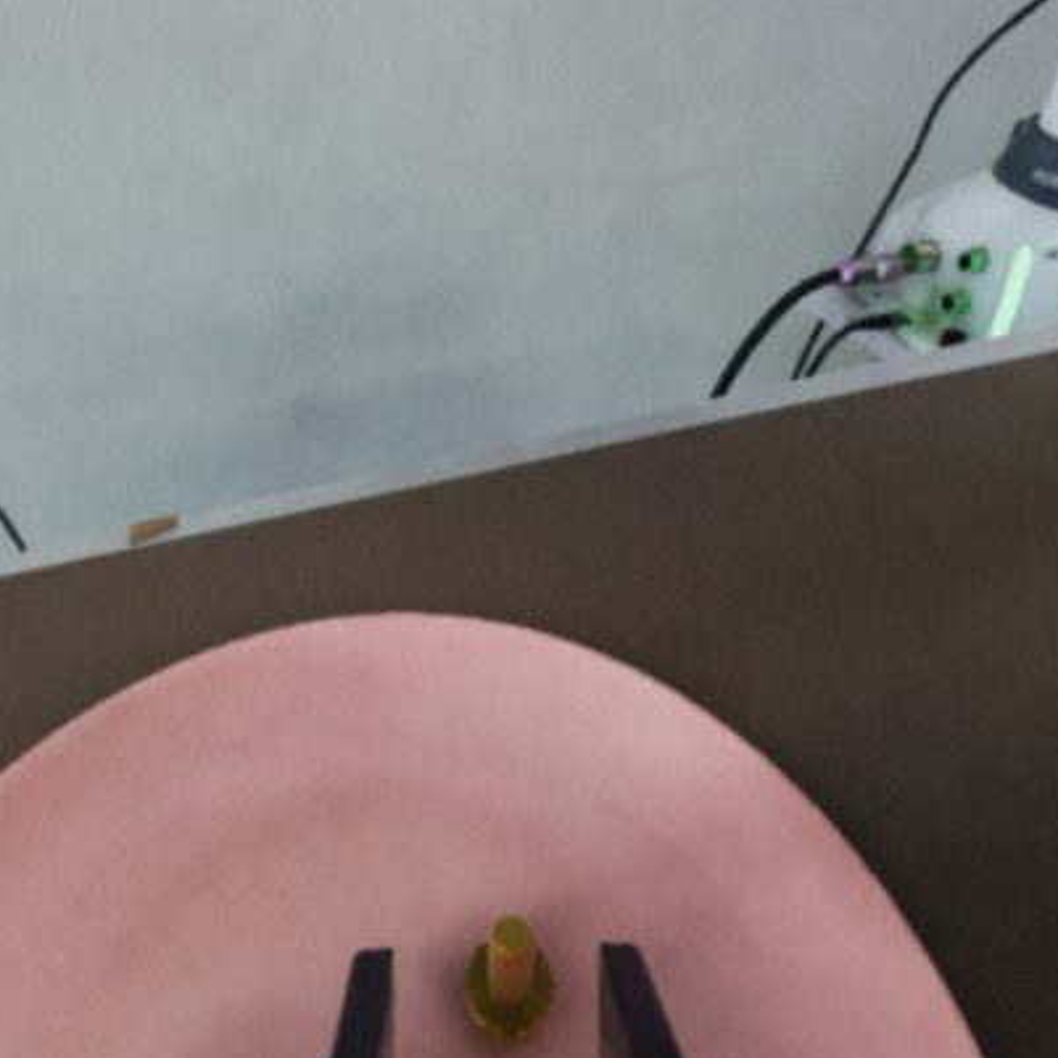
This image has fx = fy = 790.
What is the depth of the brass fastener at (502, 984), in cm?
14.8
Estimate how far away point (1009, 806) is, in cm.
18.7
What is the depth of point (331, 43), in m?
0.724
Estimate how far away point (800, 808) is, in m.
0.159
